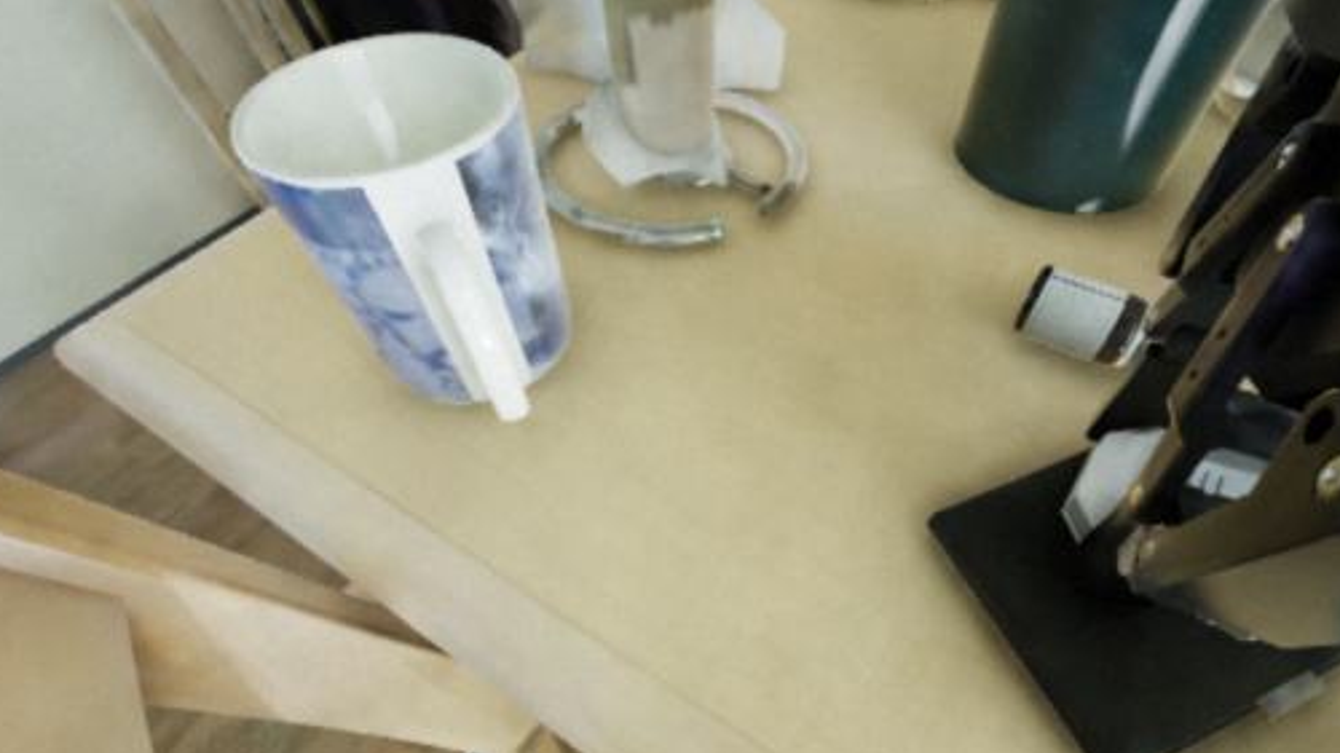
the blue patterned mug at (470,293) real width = 0.07 m
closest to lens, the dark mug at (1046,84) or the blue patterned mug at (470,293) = the blue patterned mug
